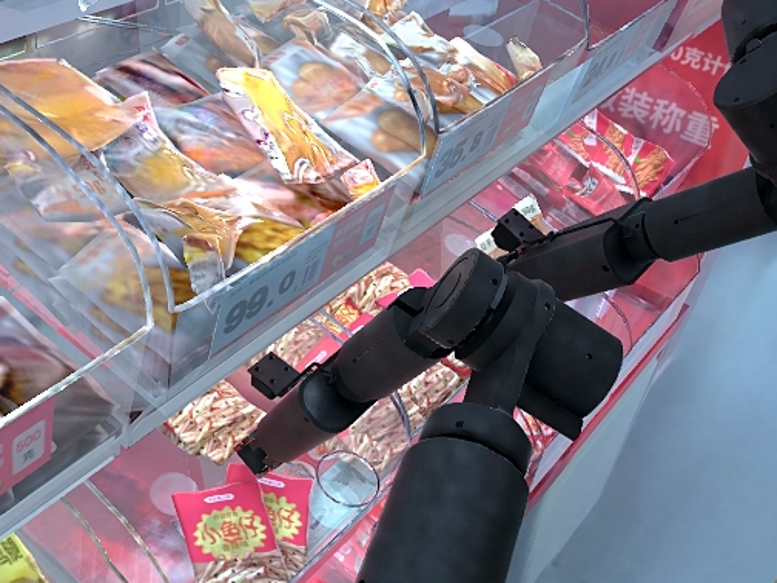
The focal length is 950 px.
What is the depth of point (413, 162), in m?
0.620
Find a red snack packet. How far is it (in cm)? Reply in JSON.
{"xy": [235, 511], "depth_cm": 78.1}
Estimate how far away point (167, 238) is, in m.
0.510
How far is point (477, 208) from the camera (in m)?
0.934
